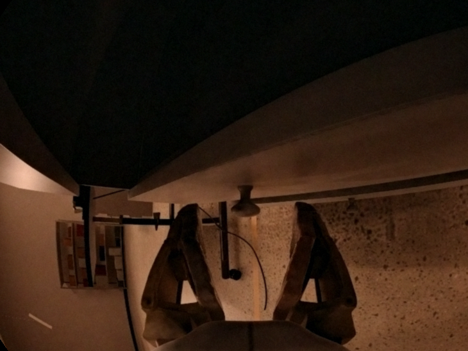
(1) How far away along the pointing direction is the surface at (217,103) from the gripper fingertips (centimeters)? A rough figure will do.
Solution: 23cm.
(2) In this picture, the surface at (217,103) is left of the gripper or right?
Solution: Confirmed: left.
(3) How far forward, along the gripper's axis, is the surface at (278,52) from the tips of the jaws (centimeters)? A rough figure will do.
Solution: About 16cm along the axis.
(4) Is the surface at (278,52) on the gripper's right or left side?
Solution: The surface at (278,52)? right.
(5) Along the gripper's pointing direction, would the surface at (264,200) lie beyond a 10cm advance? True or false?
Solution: True.
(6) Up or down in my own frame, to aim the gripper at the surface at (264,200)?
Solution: Go down.
